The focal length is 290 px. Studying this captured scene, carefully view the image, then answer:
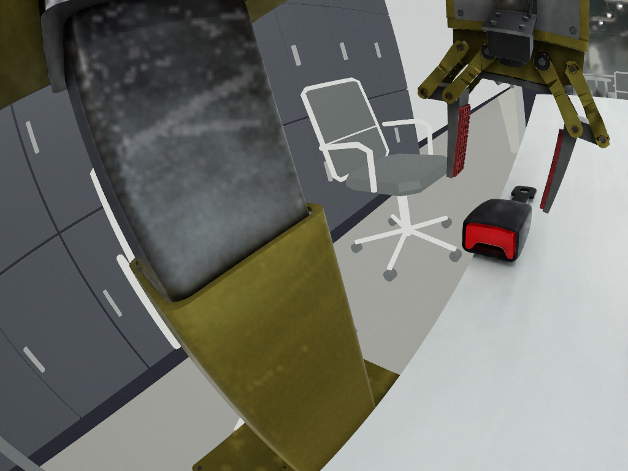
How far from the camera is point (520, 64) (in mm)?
112

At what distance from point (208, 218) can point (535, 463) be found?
0.705 feet

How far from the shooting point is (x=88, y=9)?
88 millimetres

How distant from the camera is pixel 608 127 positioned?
1.405 ft

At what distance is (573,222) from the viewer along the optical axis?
20.9 cm

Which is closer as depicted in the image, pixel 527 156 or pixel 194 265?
pixel 194 265

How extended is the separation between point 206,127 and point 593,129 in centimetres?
23.2

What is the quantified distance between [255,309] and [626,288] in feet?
0.89

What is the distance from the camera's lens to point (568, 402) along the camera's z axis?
0.09 meters

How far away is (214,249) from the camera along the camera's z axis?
17.1cm

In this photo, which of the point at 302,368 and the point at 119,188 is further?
the point at 302,368

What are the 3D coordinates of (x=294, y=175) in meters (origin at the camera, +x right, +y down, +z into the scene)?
(-0.014, -0.043, 0.209)

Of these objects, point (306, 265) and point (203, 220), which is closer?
point (203, 220)

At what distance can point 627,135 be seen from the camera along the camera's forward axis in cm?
36.2

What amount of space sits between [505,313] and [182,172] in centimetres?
21.6

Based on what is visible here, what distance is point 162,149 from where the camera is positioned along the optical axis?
0.456 ft

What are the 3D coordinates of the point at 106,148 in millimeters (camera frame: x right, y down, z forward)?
(-106, -45, 120)
